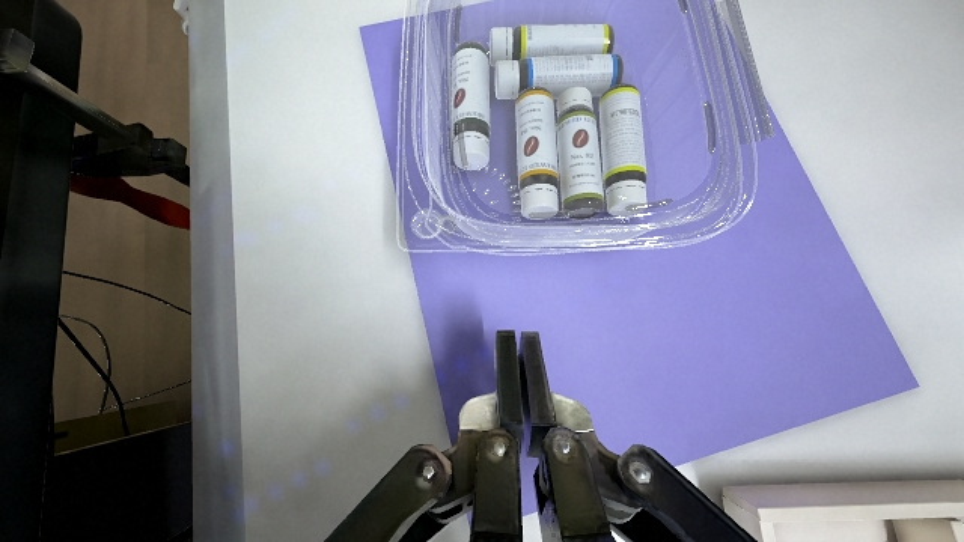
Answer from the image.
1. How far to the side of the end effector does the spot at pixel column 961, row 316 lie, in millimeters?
271 mm right
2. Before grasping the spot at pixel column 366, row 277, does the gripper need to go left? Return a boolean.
true
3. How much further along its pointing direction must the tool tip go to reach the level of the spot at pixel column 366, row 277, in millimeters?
~69 mm
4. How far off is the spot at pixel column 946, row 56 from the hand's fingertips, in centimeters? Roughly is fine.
~39 cm
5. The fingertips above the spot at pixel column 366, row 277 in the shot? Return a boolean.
false
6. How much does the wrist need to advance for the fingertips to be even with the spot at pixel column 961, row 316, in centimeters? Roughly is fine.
~5 cm
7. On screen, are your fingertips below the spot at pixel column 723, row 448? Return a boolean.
false
